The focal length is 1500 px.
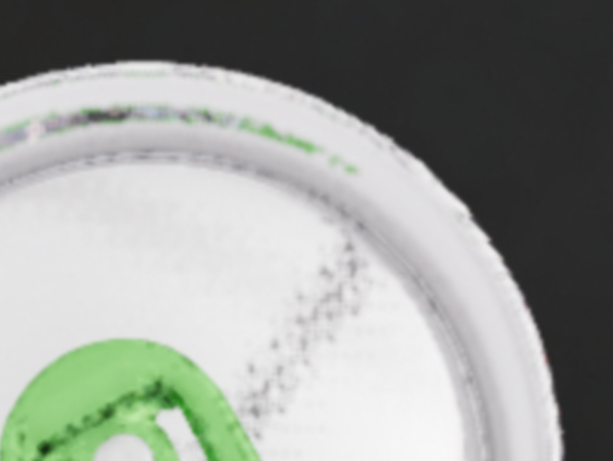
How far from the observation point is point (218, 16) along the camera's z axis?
25.5 cm

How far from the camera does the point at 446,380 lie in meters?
0.09

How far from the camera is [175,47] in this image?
0.25 m

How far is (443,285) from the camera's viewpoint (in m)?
0.10

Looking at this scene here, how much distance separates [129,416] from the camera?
92 mm

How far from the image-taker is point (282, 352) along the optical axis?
9.4 cm

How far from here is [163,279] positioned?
0.316 ft

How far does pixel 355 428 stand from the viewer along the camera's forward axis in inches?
3.63

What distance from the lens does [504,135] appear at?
245 mm
